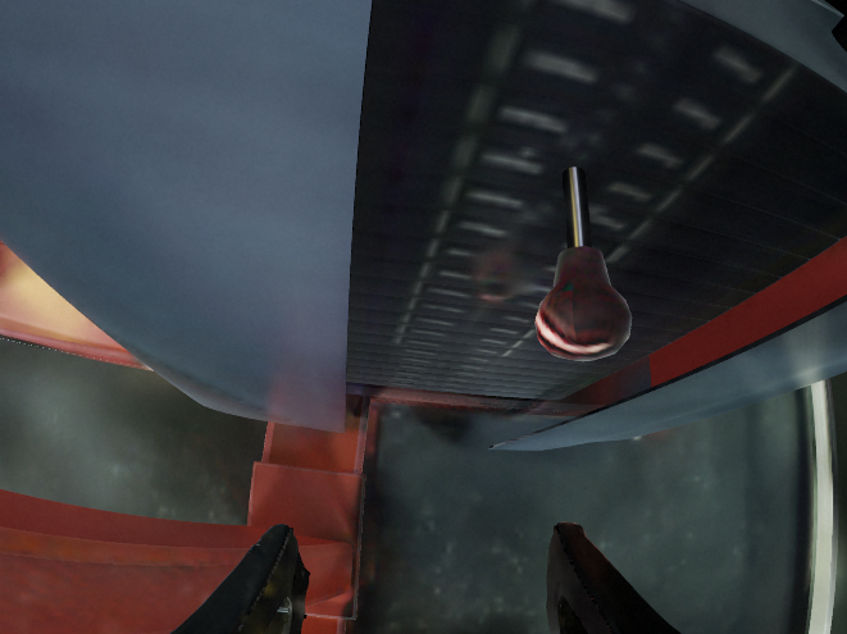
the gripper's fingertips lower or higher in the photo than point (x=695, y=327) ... Lower
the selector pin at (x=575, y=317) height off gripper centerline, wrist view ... 1.0 inches up
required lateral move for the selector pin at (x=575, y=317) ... Right
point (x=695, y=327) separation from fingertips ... 10.0 inches
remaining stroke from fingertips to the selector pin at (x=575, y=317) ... 2.0 inches
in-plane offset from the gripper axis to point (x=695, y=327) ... 6.8 inches right / 2.1 inches down
